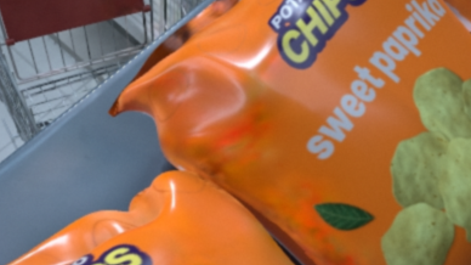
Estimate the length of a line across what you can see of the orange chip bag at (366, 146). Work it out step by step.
Real size ≈ 15.9 cm
Edges: (281, 244), (468, 31)
Apparent size = √((468 - 281)² + (244 - 31)²) = 283 px
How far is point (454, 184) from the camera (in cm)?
29.7
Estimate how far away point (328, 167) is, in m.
0.290
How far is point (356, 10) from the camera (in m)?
0.315
